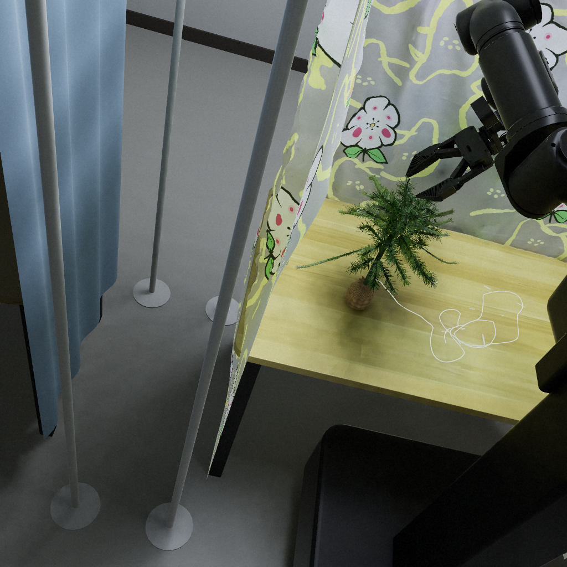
The direct distance between the small green artificial tree near (x=356, y=293) and pixel (x=108, y=453) works out to 0.98 meters.
The camera sees the small green artificial tree near (x=356, y=293) at a depth of 1.56 meters.
The estimated depth of pixel (x=39, y=346) from the camera is 1.31 meters.
